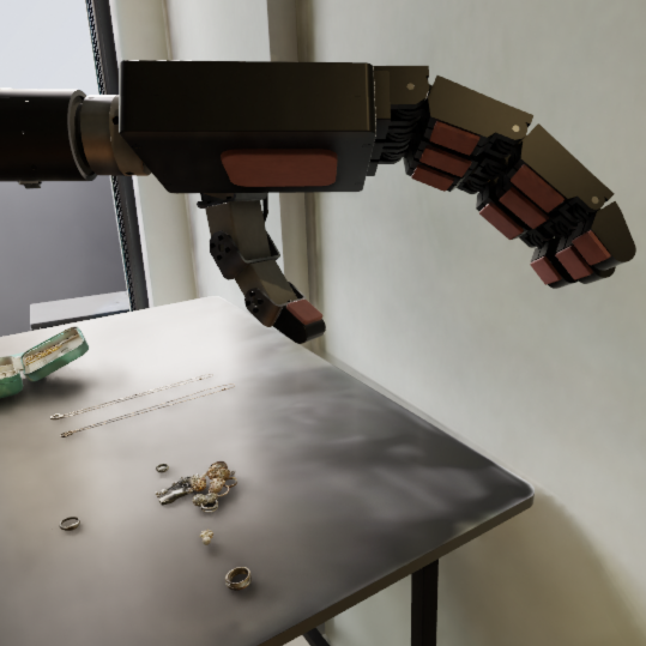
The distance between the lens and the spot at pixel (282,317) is 422 millimetres.
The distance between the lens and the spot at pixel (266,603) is 512 millimetres.
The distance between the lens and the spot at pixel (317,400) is 854 millimetres.
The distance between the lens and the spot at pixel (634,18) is 453 millimetres.
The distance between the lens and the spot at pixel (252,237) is 438 millimetres.
